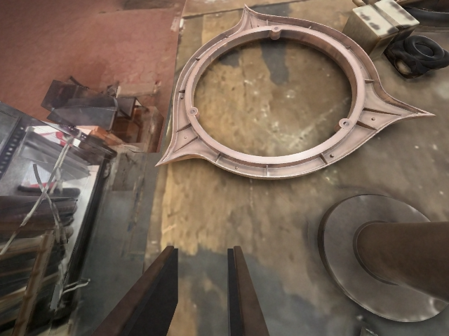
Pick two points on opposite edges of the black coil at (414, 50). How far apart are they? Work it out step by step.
Real span ≈ 5.0 cm
Edges: (409, 35), (424, 74)
Span in pixels = √((424 − 409)² + (74 − 35)²) = 42 px
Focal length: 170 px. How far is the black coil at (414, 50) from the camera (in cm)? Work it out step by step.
Depth = focal length × real span / span in pixels = 170 × 5.0 / 42 = 20.2 cm
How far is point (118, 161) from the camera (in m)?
1.260
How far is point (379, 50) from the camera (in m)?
0.208
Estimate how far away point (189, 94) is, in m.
0.216
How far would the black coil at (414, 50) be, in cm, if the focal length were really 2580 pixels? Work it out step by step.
Depth = focal length × real span / span in pixels = 2580 × 5.0 / 42 = 307.1 cm
